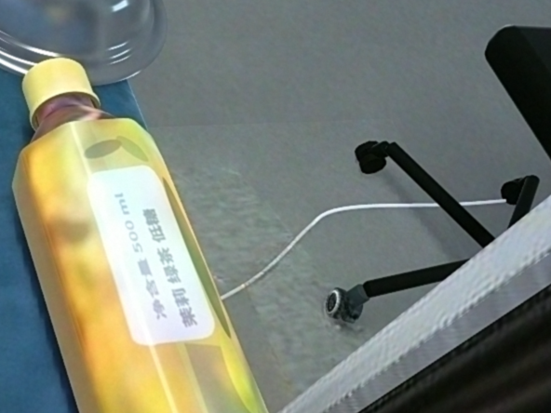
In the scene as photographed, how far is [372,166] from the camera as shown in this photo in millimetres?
1542

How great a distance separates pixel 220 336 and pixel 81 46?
7.52 inches

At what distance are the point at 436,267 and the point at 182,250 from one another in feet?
3.641

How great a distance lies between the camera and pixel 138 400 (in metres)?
0.237

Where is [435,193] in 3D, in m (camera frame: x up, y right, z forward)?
(0.024, 0.312, 1.457)

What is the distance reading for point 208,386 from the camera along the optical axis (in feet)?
0.797

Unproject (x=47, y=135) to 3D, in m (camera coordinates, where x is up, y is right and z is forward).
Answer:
(0.028, -0.090, 0.282)

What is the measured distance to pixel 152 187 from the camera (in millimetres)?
281

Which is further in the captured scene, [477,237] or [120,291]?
[477,237]

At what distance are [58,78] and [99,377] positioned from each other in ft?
0.454

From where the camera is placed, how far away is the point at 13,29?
35.9cm

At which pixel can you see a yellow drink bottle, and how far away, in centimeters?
(141, 388), 23.8 centimeters

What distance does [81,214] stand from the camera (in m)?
0.266

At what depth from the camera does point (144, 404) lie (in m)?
0.235

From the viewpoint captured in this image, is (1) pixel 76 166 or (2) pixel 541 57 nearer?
(1) pixel 76 166

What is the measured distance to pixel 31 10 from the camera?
1.158 feet

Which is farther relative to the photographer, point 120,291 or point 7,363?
point 7,363

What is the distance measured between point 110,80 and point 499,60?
87.1 centimetres
